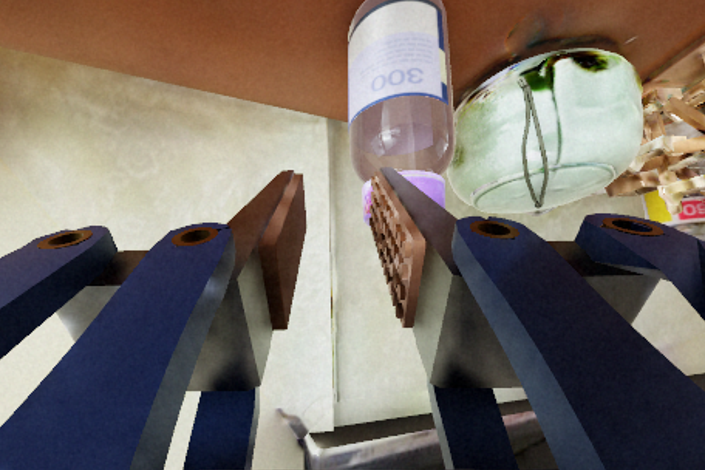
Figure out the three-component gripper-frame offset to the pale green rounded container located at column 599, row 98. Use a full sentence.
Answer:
The three-part move needed to put the fingertips on the pale green rounded container located at column 599, row 98 is 16.9 centimeters to the right, 3.2 centimeters up and 11.2 centimeters forward.
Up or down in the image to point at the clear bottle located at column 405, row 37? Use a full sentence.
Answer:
Judging by the wrist camera, the tool tip reaches alignment with the clear bottle located at column 405, row 37 by moving up.
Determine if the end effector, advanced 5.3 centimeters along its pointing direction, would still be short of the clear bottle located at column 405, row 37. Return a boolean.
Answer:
true
